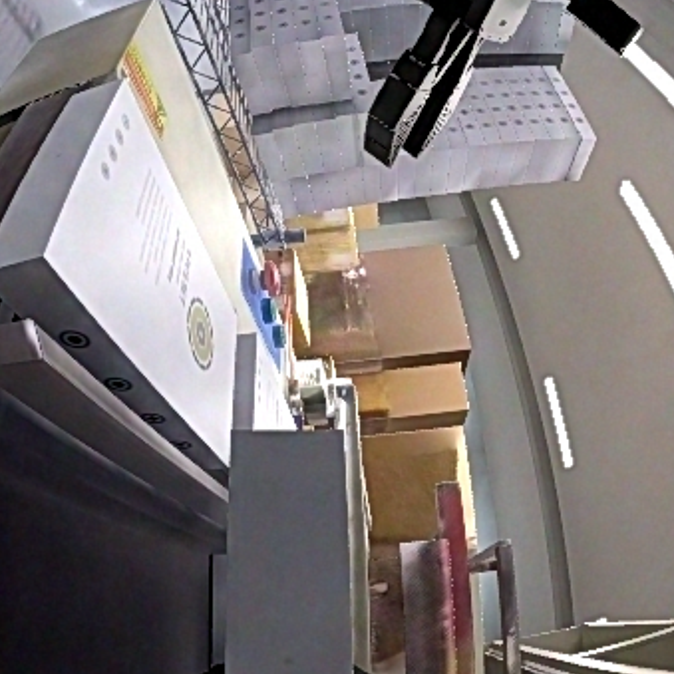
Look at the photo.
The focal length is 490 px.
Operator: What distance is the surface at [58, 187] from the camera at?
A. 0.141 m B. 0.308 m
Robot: A
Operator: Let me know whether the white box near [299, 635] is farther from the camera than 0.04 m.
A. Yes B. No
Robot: A
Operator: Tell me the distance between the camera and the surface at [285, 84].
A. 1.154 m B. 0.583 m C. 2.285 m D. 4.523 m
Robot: B
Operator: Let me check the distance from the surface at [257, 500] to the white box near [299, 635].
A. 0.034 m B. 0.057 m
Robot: A
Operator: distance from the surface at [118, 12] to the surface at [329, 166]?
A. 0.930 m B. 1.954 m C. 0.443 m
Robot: C
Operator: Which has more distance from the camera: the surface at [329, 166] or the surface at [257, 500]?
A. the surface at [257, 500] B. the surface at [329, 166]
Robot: B
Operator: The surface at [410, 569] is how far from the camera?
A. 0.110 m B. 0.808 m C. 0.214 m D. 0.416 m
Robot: B
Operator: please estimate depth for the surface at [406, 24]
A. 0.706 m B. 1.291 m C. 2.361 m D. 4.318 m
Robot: A
